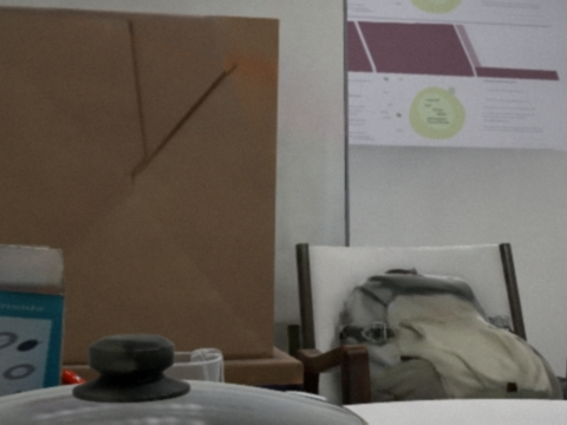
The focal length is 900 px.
[request] how far away is the spot at column 314, row 121 from the camera in this shot
I need it in centimeters. A rough figure will do. Number only.
[reply] 184
[request] How far does the camera sit from the spot at column 336, row 133? I need it in centimeters. A rough figure will do. Number only.
[reply] 185
[request] What depth would a depth sensor at the camera report for the spot at column 85, row 61? I need it in centimeters. A rough figure will do. Number only.
[reply] 140
[request] Say whether the spot at column 430, row 262 sits closer to the lens than the spot at column 469, row 379 does.
[reply] no
